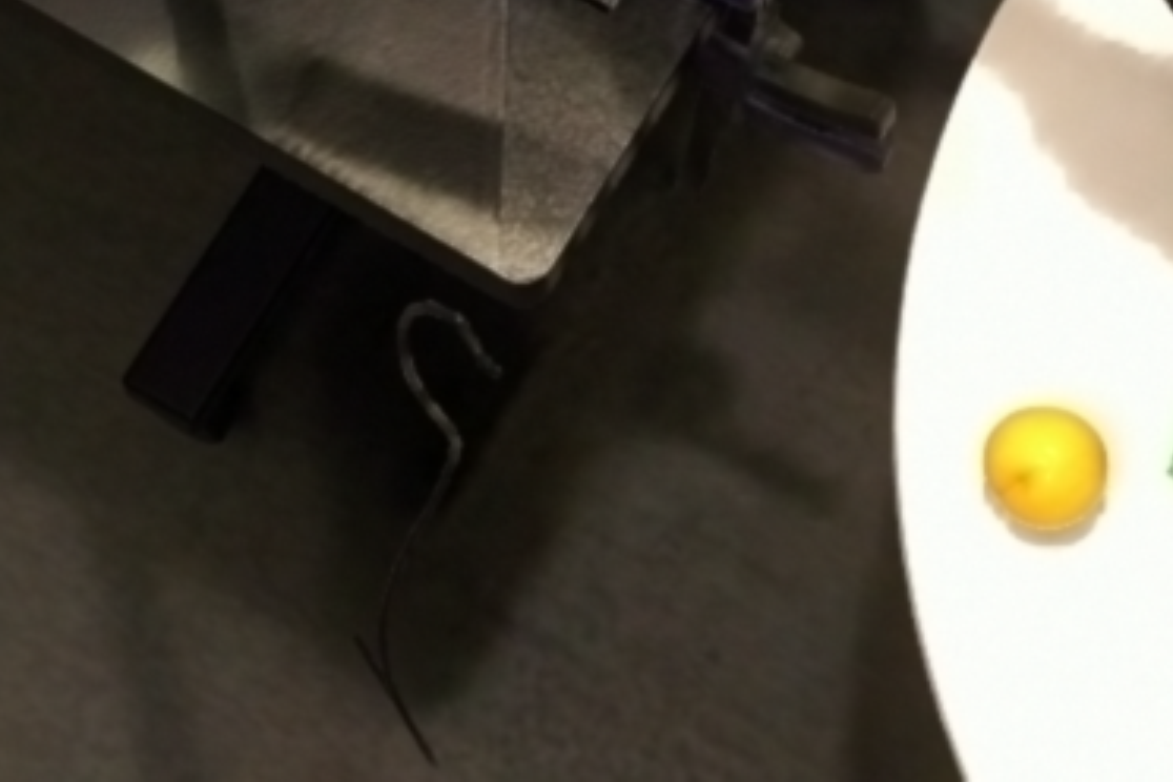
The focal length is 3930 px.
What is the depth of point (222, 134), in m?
1.981
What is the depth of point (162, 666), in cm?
270.5
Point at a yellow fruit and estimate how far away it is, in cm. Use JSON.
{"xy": [1038, 480], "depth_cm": 191.5}
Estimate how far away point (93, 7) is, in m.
1.979
